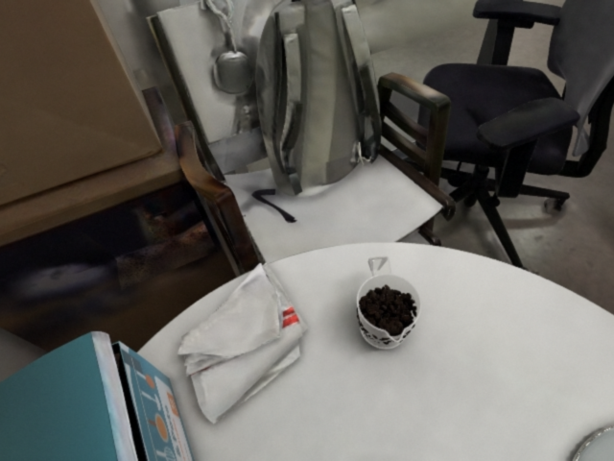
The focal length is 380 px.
How far away does pixel x=570, y=357 sit from the point where this was shot? Reply in plain English.
=> In this image, the depth of pixel x=570, y=357 is roughly 51.5 cm.
distance from camera to the folded towel at pixel x=214, y=395? Reply in plain English.
=> From the lens, the folded towel at pixel x=214, y=395 is about 49.6 cm away.
Which is the more faraway one, the office chair at pixel x=611, y=39 or pixel x=531, y=23? Reply in plain English.
=> Given the office chair at pixel x=611, y=39 and pixel x=531, y=23, the farther one from the lens is pixel x=531, y=23.
What is the Euclidean distance between the folded towel at pixel x=214, y=395 and the office chair at pixel x=611, y=39? Reply in plain English.
=> The straight-line distance between the folded towel at pixel x=214, y=395 and the office chair at pixel x=611, y=39 is 124.1 cm.
What depth would a depth sensor at the camera report for the clear container at pixel x=382, y=266? Reply in plain English.
=> The estimated depth of the clear container at pixel x=382, y=266 from the camera is 52.1 cm.
Is the white cloth at pixel x=208, y=346 more than 26 cm from where the picture was taken?
=> Yes.
